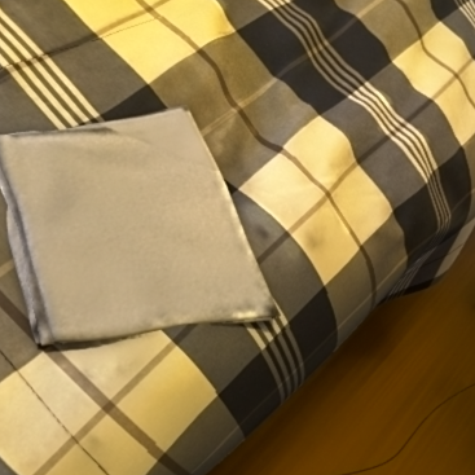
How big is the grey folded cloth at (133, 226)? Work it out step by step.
Actual span: about 20.3 cm
Opposite edges: (10, 246), (236, 211)
Span in the image = sqrt((236 - 10)^2 + (246 - 211)^2) = 229 px
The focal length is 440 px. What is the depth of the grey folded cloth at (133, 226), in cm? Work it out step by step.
Distance from the camera = focal length * actual span / span in the image = 440 * 20.3 / 229 = 39.0 cm
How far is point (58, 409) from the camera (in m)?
0.346
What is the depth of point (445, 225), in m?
0.616
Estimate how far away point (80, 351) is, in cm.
36.9
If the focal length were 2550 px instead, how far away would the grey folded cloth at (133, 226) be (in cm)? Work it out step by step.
Distance from the camera = focal length * actual span / span in the image = 2550 * 20.3 / 229 = 226.0 cm
